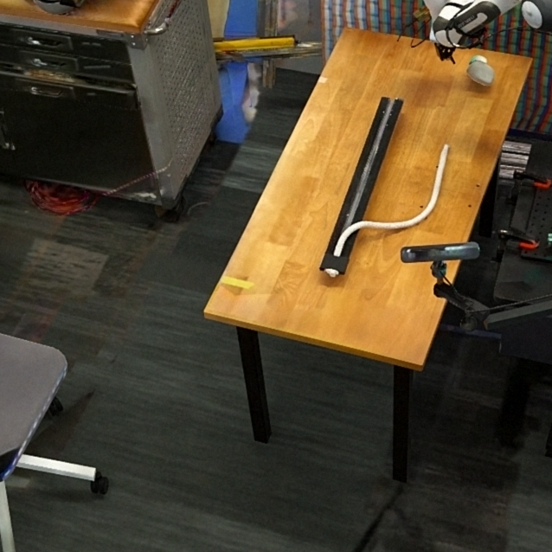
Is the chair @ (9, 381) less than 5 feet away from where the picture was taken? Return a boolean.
false

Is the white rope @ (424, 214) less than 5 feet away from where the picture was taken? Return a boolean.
false

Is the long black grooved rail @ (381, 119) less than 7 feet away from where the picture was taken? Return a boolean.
false

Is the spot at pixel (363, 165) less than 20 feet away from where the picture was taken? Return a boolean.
true

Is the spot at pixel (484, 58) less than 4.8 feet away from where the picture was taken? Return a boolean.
false

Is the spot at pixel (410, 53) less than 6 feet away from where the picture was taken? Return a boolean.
false

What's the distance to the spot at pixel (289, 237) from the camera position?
The depth is 11.2 feet.

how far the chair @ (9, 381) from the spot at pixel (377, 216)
I'd say 3.7 feet.

